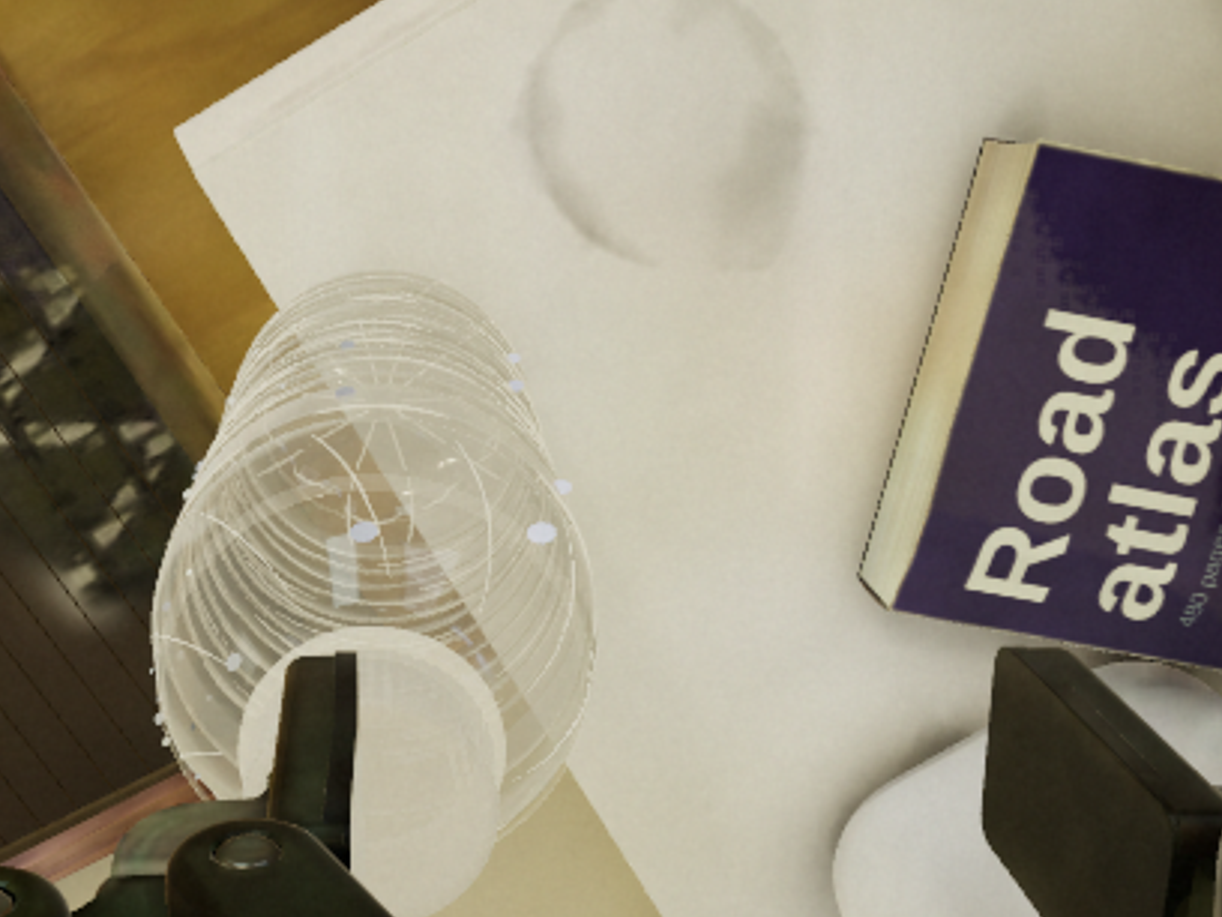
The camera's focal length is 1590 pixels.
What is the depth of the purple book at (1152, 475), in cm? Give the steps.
Physical span ≈ 10.6 cm
Opposite edges: (1120, 652), (1207, 173)
Span in pixels = sqrt((1207 - 1120)^2 + (652 - 173)^2) = 487 px
Distance = focal length * physical span / span in pixels = 1590 * 10.6 / 487 = 34.6 cm
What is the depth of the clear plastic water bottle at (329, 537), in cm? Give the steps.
Physical span ≈ 5.6 cm
Opposite edges: (180, 516), (592, 575)
Span in pixels = sqrt((592 - 180)^2 + (575 - 516)^2) = 416 px
Distance = focal length * physical span / span in pixels = 1590 * 5.6 / 416 = 21.4 cm
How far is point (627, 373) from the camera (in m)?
0.361
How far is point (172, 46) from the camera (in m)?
0.978
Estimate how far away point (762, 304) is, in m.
0.357
